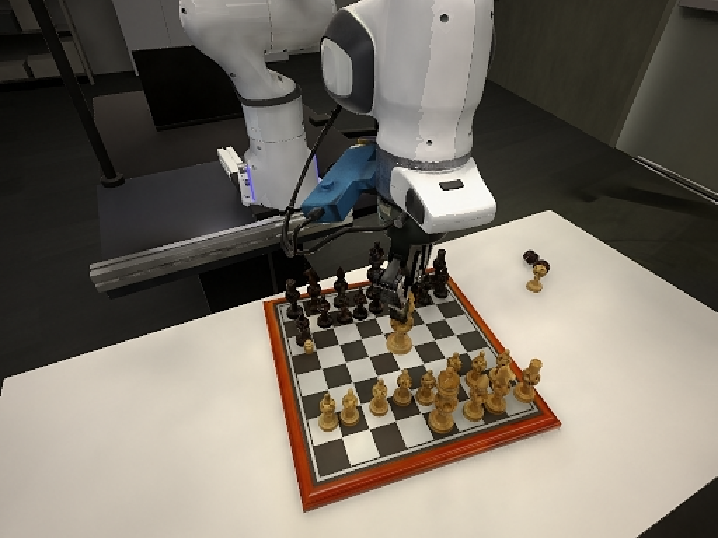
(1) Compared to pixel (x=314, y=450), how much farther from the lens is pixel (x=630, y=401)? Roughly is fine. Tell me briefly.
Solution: Just about 3 inches.
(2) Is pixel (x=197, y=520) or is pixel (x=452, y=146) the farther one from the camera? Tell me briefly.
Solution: Pixel (x=197, y=520), I'd say.
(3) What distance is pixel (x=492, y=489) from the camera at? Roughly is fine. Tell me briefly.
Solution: Close to 20 inches.
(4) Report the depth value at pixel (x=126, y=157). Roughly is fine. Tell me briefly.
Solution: Close to 45 inches.
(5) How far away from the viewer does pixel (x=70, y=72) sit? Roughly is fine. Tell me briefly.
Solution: About 33 inches.
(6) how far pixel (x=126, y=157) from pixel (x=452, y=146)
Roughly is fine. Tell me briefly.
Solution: Close to 44 inches.
